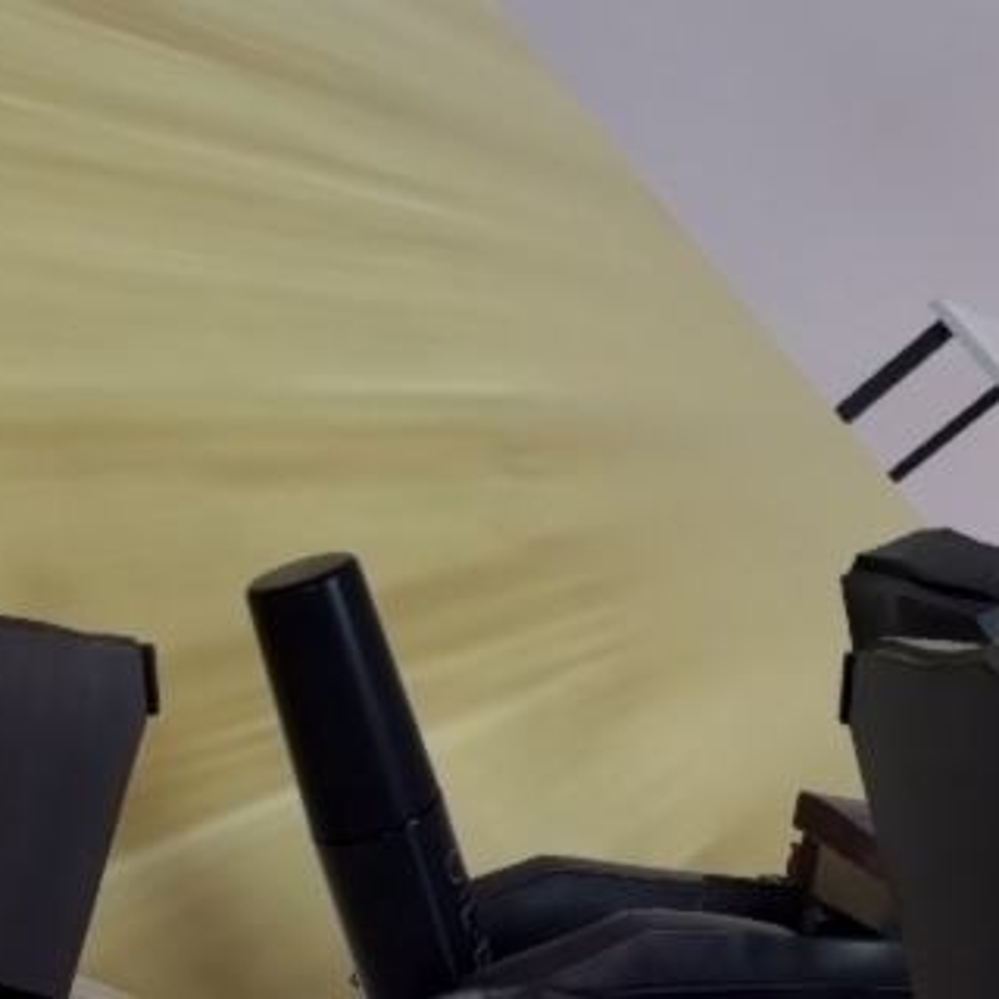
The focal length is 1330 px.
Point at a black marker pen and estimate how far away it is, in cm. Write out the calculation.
Location: (410, 925)
Edge pixels: (337, 923), (470, 881)
Apparent span = sqrt((470 - 337)^2 + (923 - 881)^2) = 139 px
True span ≈ 1.6 cm
Depth = focal length * true span / apparent span = 1330 * 1.6 / 139 = 15.3 cm
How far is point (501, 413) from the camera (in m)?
0.618
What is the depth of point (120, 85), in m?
0.560
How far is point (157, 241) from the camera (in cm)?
49.4
